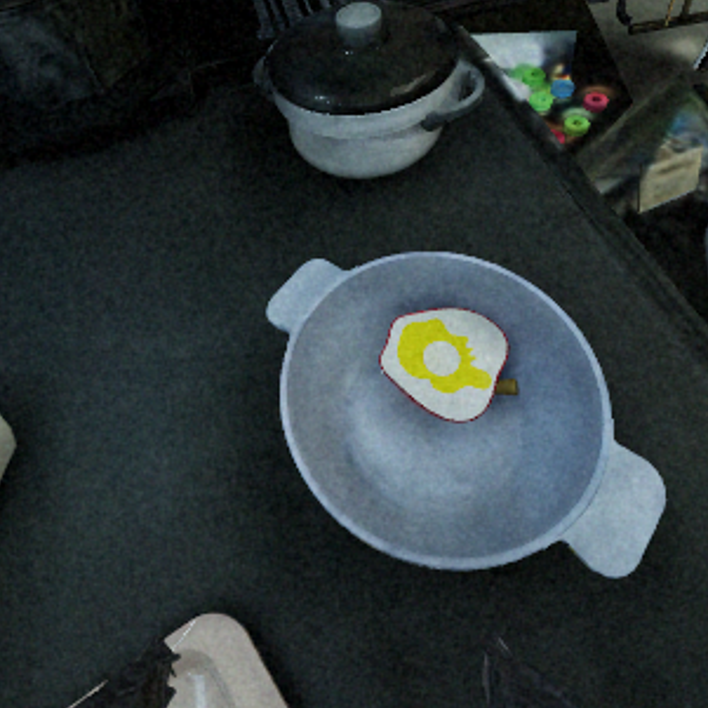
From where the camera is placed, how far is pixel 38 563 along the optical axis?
0.720 ft

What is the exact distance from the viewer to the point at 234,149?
310 mm

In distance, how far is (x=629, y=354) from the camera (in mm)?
234

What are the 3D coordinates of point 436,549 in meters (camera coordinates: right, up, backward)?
(0.028, -0.062, -0.186)

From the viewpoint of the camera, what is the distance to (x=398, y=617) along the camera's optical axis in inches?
8.04

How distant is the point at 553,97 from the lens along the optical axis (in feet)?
2.093

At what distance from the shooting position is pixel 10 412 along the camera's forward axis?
0.808 feet

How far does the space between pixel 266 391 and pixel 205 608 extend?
0.091 meters

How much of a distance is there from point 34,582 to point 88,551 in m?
0.025

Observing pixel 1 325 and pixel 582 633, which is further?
pixel 1 325

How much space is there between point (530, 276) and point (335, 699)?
0.206 meters

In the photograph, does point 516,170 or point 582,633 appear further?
point 516,170

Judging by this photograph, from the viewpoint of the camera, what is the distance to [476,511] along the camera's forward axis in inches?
8.29

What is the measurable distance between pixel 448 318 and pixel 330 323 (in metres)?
0.056

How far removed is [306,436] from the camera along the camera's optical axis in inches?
7.91

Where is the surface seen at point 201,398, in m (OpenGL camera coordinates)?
(-0.081, -0.014, -0.242)
